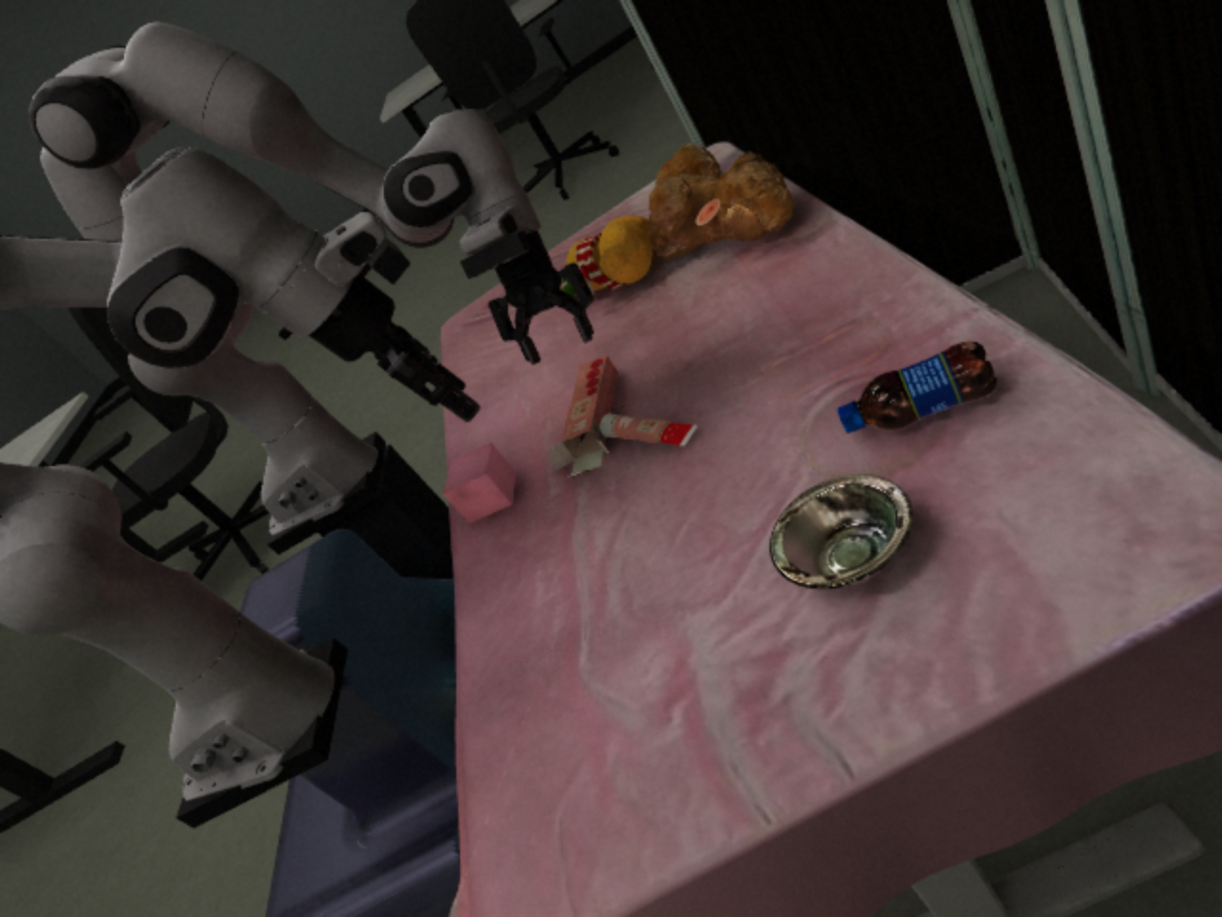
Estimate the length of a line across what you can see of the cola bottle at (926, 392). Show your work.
Real span: about 5.4 cm
Opposite edges: (915, 363), (935, 414)
Apparent span = sqrt((935 - 915)^2 + (414 - 363)^2) = 55 px
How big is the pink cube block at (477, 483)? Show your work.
Real span: about 10.2 cm
Opposite edges: (447, 499), (511, 467)
Apparent span = sqrt((511 - 447)^2 + (499 - 467)^2) = 72 px
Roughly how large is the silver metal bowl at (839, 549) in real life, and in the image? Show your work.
Real span: about 13.0 cm
Opposite edges: (771, 531), (910, 531)
Apparent span = 910 - 771 = 139 px
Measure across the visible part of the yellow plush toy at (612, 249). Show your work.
Real span: about 10.0 cm
Opposite edges: (601, 231), (633, 282)
Apparent span = sqrt((633 - 601)^2 + (282 - 231)^2) = 60 px
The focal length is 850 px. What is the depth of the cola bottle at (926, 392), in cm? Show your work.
Distance = focal length * real span / apparent span = 850 * 5.4 / 55 = 83.5 cm
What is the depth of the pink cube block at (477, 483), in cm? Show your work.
Distance = focal length * real span / apparent span = 850 * 10.2 / 72 = 120.4 cm
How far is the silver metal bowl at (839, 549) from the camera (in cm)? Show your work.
Distance = focal length * real span / apparent span = 850 * 13.0 / 139 = 79.5 cm
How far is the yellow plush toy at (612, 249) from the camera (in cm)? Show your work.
Distance = focal length * real span / apparent span = 850 * 10.0 / 60 = 141.7 cm
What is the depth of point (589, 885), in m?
0.686
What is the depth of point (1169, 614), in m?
0.598
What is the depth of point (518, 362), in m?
1.465
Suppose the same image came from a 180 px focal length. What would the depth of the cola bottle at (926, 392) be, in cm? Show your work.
Distance = focal length * real span / apparent span = 180 * 5.4 / 55 = 17.7 cm
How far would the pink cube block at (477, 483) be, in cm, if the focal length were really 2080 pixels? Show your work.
Distance = focal length * real span / apparent span = 2080 * 10.2 / 72 = 294.7 cm
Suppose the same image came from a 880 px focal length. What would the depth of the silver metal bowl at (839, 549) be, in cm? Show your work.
Distance = focal length * real span / apparent span = 880 * 13.0 / 139 = 82.3 cm
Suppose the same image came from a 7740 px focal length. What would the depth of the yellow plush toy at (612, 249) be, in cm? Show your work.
Distance = focal length * real span / apparent span = 7740 * 10.0 / 60 = 1290.0 cm
